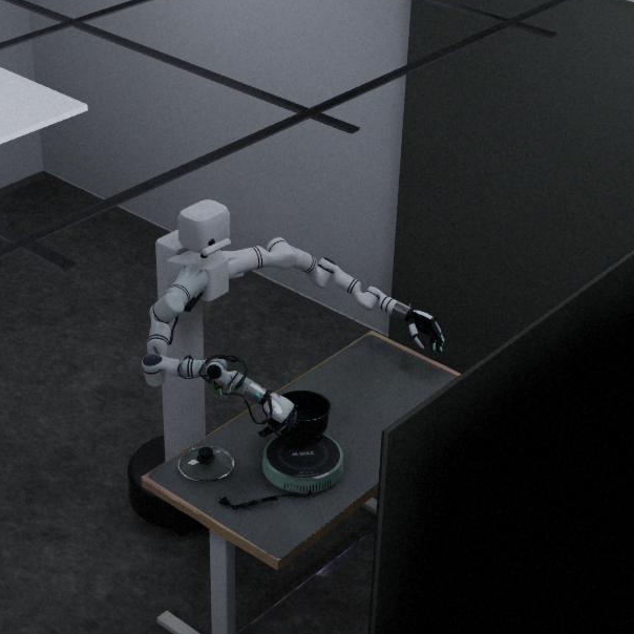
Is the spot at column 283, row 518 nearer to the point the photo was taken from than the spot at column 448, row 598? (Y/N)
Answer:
N
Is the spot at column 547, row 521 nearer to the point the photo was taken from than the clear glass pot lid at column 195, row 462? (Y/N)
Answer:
Y
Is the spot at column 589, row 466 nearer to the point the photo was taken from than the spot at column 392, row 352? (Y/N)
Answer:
Y
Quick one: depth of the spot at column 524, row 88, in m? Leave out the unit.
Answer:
5.29
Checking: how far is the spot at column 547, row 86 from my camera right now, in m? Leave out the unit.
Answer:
5.21
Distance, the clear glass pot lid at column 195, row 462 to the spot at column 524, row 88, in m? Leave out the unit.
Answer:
2.05
